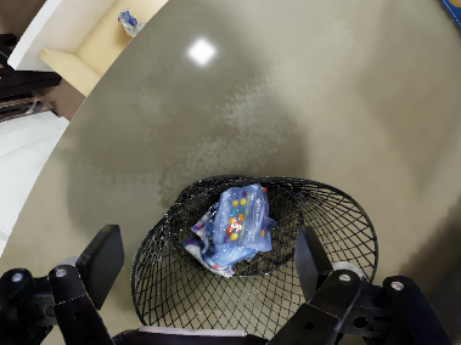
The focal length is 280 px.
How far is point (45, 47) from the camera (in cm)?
27.8
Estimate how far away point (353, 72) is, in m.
0.261
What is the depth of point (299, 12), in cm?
23.5
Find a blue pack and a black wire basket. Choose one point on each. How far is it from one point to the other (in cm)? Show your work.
Blue pack: pixel (240, 222), depth: about 27.0 cm
Black wire basket: pixel (241, 181), depth: about 17.5 cm
Offset in the image plane: about 3.7 cm
Depth offset = 27.0 - 17.5 = 9.5 cm
Distance = sqrt(offset in the image plane^2 + depth offset^2) = sqrt(3.7^2 + 9.5^2) = 10.2 cm
